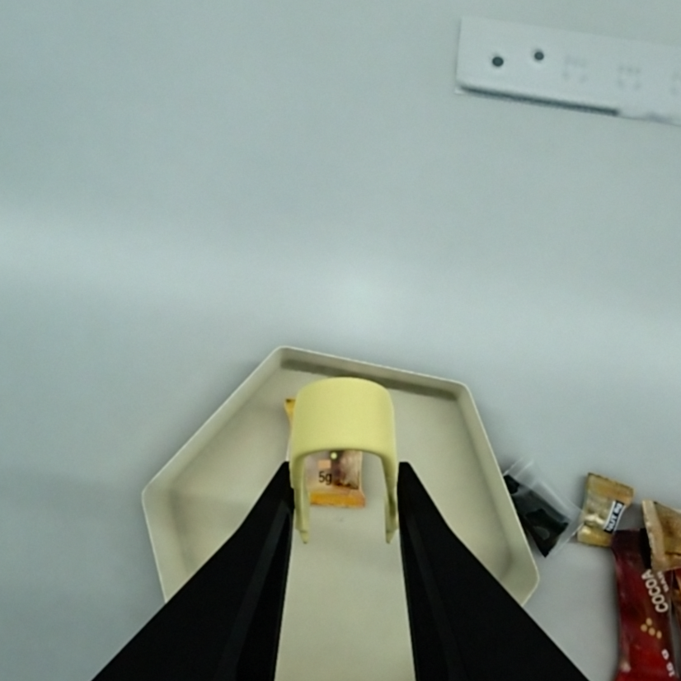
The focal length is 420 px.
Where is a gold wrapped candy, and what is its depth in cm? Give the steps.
Pixel: (598, 526)
Edges: (600, 545), (611, 480)
Size in the image = sqrt((611 - 600)**2 + (545 - 480)**2) = 66 px
Actual size ~ 4.0 cm
Distance from the camera = focal length * actual size / size in the image = 420 * 4.0 / 66 = 25.5 cm
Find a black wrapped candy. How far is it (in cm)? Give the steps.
Pixel: (541, 514)
Edges: (505, 471), (568, 539)
Size in the image = sqrt((568 - 505)**2 + (539 - 471)**2) = 93 px
Actual size ~ 5.5 cm
Distance from the camera = focal length * actual size / size in the image = 420 * 5.5 / 93 = 24.8 cm
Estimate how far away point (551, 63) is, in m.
0.338
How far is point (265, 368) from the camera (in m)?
0.265
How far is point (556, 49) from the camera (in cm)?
34.1
